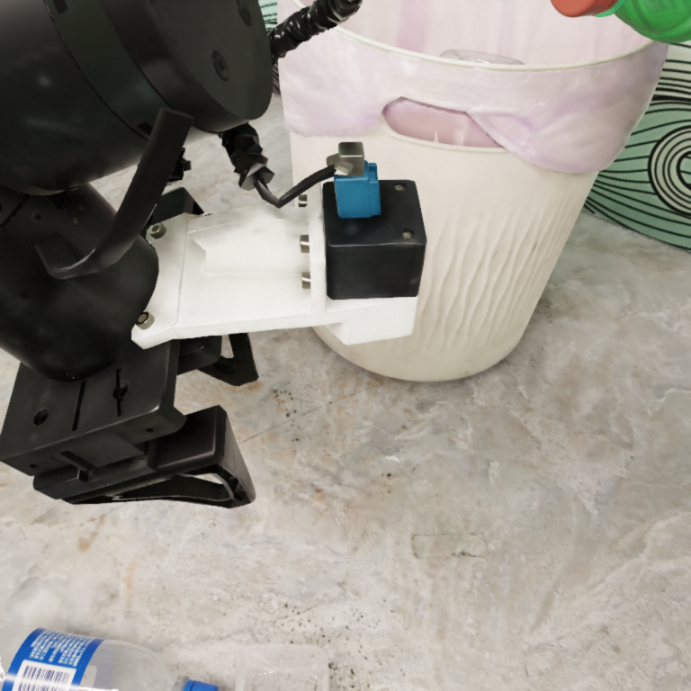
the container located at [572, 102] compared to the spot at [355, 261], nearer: spot at [355, 261]
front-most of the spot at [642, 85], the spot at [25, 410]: spot at [25, 410]
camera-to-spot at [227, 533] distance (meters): 0.498
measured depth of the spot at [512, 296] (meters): 0.536
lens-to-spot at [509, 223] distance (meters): 0.464
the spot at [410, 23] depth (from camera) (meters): 0.597
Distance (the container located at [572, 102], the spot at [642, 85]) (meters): 0.055
